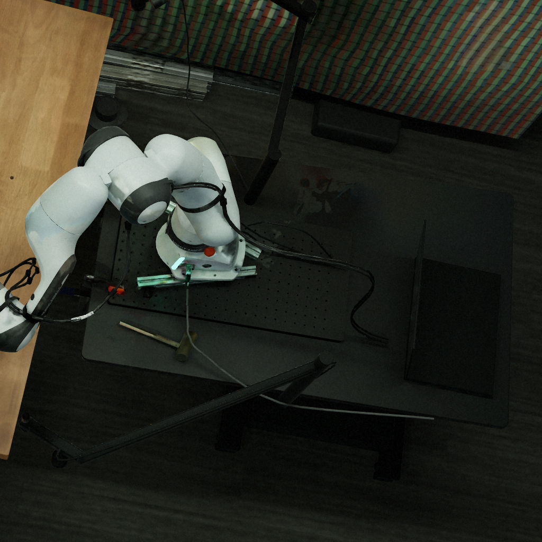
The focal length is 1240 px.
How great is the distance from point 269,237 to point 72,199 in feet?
2.904

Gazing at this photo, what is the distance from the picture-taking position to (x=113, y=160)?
244.4 centimetres

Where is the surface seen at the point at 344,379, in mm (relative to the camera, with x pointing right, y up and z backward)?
(185, -273, -3119)

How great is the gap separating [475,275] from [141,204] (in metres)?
1.186

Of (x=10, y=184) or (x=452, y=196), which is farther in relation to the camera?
(x=452, y=196)

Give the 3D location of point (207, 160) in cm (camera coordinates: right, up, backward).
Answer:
(-13.5, 23.6, -263.2)

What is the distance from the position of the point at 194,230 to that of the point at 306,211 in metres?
0.478

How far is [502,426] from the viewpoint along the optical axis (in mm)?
3177

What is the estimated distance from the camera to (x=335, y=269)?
320.2cm

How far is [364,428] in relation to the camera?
12.053ft

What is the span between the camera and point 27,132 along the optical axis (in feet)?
10.291

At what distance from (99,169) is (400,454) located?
1.699m

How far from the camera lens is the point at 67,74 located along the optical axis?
10.561 ft

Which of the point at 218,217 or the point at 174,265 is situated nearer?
the point at 218,217

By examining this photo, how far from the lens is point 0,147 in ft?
10.187

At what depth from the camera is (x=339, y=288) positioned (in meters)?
3.186

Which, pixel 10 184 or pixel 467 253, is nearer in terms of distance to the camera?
pixel 10 184
